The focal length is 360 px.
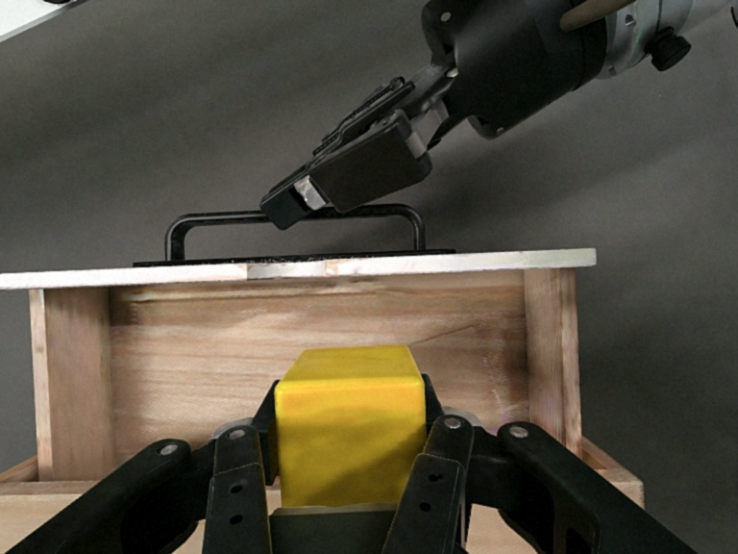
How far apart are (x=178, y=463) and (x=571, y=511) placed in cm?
10.0

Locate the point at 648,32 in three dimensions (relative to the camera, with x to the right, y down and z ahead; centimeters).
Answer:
(11.6, -10.2, 14.8)

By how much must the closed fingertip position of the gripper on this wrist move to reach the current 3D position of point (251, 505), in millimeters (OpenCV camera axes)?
(-19, -5, -83)

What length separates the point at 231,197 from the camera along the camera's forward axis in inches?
15.18

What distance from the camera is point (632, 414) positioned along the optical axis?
37.1 cm

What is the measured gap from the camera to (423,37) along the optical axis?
0.379 metres

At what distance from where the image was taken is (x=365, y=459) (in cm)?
11.6

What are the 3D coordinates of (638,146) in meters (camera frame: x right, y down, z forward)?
(0.281, -0.136, 0.371)

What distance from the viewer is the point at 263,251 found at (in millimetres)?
384

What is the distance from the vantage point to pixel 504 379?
10.03 inches

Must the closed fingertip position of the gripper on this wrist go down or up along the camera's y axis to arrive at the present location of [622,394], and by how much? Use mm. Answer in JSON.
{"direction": "down", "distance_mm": 70}

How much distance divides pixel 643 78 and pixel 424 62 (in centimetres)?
22.8

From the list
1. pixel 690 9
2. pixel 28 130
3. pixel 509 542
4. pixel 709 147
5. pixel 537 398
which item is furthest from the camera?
pixel 28 130

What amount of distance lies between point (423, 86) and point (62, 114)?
0.434m

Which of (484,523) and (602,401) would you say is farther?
(602,401)

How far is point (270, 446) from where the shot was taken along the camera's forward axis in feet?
0.394

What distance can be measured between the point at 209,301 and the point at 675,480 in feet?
1.601

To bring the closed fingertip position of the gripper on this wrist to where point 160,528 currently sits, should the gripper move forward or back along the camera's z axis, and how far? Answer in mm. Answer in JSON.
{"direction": "back", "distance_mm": 56}

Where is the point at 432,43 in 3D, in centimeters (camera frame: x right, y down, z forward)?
(3.3, -11.9, 18.2)

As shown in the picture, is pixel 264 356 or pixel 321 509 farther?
pixel 264 356

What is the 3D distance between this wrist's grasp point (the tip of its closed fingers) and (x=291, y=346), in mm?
114

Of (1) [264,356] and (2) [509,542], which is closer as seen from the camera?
(2) [509,542]

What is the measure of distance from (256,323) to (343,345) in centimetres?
6.6

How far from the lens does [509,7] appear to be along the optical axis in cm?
14.6

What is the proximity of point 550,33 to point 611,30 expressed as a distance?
0.034 metres

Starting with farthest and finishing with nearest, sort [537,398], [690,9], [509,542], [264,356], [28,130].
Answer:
[28,130]
[264,356]
[537,398]
[509,542]
[690,9]

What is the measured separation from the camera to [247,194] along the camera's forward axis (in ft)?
1.263
